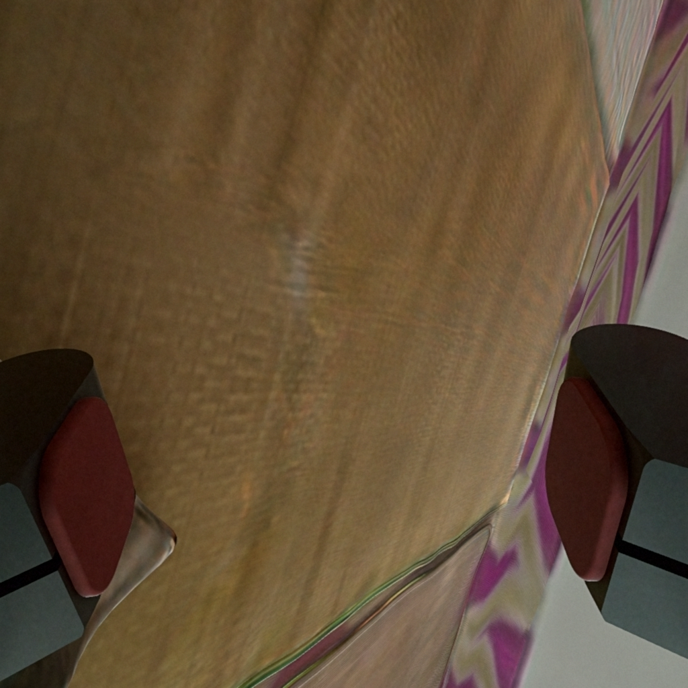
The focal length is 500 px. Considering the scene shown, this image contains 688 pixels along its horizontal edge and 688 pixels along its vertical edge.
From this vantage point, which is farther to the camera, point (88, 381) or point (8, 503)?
point (88, 381)

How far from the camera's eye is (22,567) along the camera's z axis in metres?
0.081

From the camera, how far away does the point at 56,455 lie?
84 mm

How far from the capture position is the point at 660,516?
0.249 feet

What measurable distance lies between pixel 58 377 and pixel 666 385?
11.7 cm

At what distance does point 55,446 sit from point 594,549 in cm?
9.4

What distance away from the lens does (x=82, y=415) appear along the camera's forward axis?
0.094 m

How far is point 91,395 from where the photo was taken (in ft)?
0.341

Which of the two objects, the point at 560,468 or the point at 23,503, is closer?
the point at 23,503

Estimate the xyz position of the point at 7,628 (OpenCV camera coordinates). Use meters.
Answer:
(-0.056, 0.048, 0.083)

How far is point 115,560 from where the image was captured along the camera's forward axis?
0.337 feet

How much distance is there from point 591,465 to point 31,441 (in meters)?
0.096

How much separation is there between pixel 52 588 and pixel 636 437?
3.92 inches

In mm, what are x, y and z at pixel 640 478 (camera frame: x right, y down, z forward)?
(45, 20, 75)

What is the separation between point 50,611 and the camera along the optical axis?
3.42 inches

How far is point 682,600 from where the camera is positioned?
0.262 feet

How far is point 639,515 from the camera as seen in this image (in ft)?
0.255

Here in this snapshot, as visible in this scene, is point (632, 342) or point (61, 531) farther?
point (632, 342)

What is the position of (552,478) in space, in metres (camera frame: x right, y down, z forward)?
(0.046, 0.029, 0.109)
